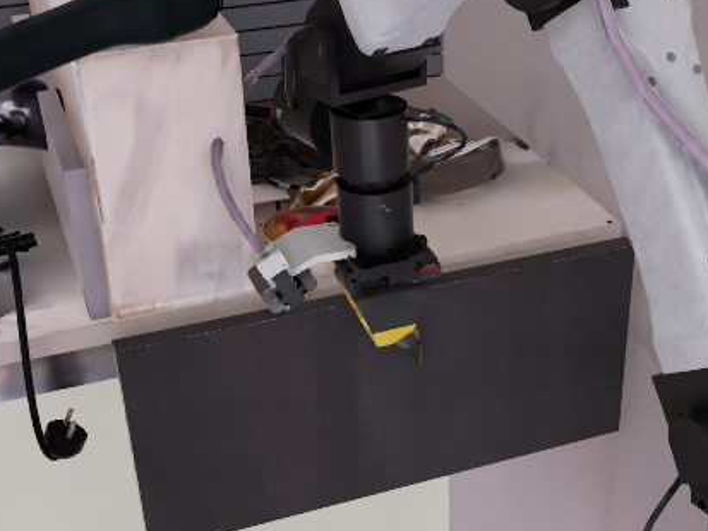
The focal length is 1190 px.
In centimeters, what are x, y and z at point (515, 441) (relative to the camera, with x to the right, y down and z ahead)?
(15.0, 16.3, 109.3)

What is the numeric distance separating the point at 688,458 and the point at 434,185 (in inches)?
21.52

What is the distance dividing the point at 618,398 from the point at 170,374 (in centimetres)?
43.1

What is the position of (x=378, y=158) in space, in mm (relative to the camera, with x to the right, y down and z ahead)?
(17, -76, 855)

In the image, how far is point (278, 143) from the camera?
1.173 m

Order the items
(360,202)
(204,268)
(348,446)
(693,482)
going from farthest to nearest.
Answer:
(348,446)
(204,268)
(360,202)
(693,482)

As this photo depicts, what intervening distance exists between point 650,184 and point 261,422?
1.600 ft

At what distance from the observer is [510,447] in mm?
1095

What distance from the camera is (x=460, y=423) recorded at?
1062mm

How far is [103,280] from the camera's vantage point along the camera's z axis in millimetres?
940

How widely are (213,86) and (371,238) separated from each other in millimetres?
161

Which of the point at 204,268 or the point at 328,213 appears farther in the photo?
the point at 328,213

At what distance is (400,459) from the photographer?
1.058 metres

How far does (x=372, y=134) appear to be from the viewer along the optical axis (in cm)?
84.6

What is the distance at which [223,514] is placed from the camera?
1.020 m

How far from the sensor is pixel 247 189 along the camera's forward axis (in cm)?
93.5

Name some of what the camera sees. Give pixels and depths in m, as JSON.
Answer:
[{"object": "dark grey drawer", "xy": [487, 370], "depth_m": 1.045}, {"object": "board", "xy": [79, 214], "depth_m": 0.910}]

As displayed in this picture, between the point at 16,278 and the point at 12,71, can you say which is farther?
the point at 16,278
